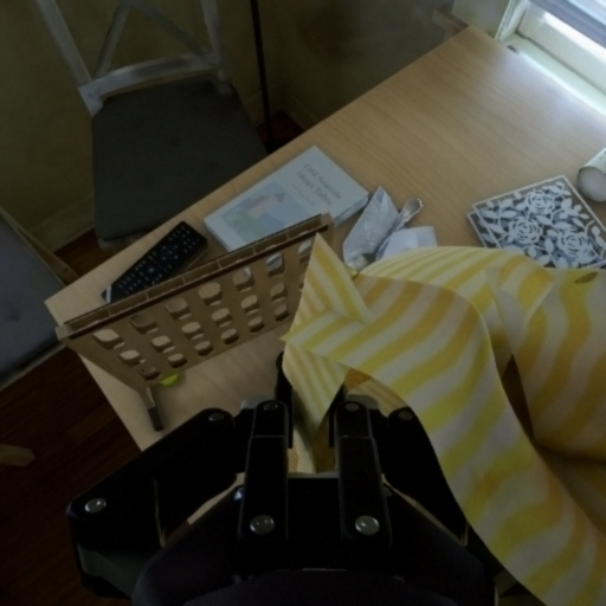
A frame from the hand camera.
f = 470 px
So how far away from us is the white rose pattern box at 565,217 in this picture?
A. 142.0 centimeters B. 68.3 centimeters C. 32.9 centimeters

B

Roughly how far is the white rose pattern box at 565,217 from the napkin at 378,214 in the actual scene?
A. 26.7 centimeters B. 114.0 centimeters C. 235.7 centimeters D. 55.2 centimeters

A

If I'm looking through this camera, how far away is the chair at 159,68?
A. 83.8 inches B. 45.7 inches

B

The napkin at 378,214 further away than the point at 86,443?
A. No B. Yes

A

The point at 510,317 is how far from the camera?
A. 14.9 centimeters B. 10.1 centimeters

A

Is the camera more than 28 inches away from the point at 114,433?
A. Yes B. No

A

